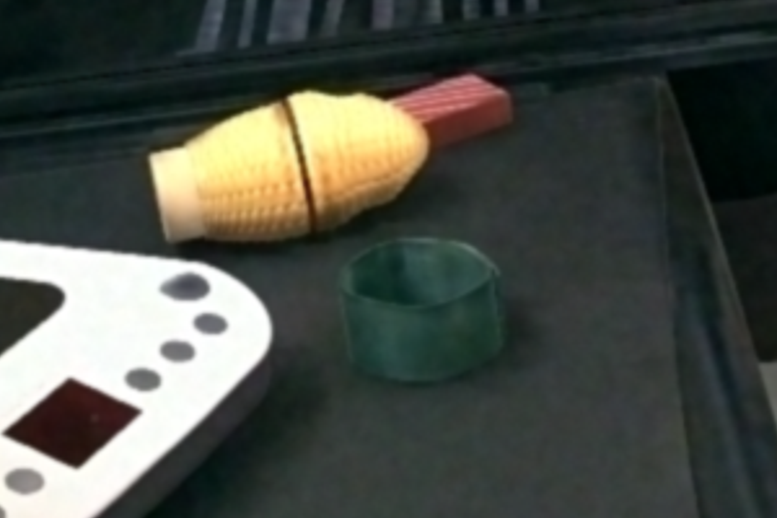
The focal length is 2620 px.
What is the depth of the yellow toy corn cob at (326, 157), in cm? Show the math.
True size ~ 8.0 cm
Edges: (158, 199), (427, 132)
Size in pixels = sqrt((427 - 158)**2 + (199 - 132)**2) = 277 px
Depth = focal length * true size / size in pixels = 2620 * 8.0 / 277 = 75.7 cm
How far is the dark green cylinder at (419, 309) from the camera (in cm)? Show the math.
True size ~ 4.1 cm
Edges: (344, 322), (502, 295)
Size in pixels = sqrt((502 - 344)**2 + (322 - 295)**2) = 160 px
Depth = focal length * true size / size in pixels = 2620 * 4.1 / 160 = 67.1 cm
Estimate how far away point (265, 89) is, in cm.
85.6
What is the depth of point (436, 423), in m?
0.649
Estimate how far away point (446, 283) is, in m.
0.699
